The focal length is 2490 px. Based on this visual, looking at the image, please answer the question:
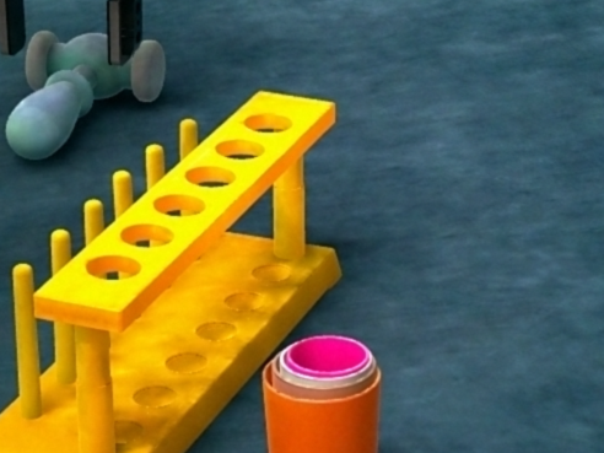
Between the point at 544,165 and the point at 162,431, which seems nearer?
the point at 162,431

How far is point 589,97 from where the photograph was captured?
1.382 meters

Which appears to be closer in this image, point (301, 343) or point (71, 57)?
point (301, 343)

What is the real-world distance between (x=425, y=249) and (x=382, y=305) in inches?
2.52

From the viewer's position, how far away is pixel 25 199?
4.130 ft

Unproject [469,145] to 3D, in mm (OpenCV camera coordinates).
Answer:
(89, -43, 1318)

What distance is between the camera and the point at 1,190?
127.0cm

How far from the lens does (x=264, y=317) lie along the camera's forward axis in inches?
43.29

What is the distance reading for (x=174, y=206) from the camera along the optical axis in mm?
1041

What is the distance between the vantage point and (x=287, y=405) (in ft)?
3.109

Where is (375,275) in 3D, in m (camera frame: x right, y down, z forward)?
(0.034, 0.023, 1.171)

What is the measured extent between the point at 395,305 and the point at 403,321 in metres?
0.017

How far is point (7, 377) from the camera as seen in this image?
1.081m

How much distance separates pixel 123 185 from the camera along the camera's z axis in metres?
1.074

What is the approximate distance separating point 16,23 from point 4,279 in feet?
0.707

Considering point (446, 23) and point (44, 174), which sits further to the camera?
point (446, 23)

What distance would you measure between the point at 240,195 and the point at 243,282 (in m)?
0.100
